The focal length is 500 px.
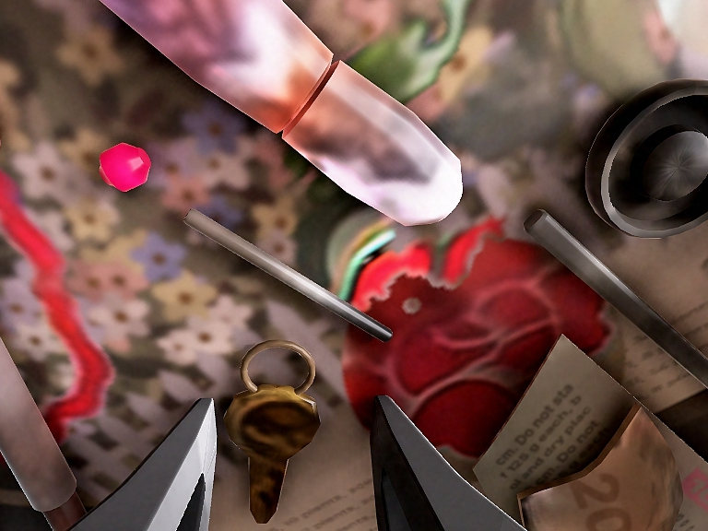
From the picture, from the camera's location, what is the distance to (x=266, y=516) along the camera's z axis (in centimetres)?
12.2

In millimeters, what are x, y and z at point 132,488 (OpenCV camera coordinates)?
(-32, 32, 71)

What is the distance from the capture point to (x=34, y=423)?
0.317 feet

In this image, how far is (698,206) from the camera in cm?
8.9

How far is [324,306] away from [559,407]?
56 millimetres

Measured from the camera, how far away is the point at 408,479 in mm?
79

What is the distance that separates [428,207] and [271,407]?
0.181ft

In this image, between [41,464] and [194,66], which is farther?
[41,464]

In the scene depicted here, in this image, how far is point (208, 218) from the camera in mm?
85

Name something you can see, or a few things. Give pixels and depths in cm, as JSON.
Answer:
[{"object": "thin metal pin", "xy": [198, 225], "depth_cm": 8.4}, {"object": "dark grey stick", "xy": [570, 258], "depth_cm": 9.4}, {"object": "key", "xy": [260, 416], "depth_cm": 10.6}, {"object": "black round button", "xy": [672, 176], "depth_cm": 8.4}]

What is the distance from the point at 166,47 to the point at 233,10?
0.011m

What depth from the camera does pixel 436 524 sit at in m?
0.066

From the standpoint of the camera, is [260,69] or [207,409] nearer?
[260,69]

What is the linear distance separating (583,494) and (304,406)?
0.069 metres

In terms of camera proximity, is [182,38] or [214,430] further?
[214,430]

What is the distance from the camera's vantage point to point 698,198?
0.294ft

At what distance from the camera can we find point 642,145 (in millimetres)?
83

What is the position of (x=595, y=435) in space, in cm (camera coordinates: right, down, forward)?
(5.4, 3.8, 11.5)
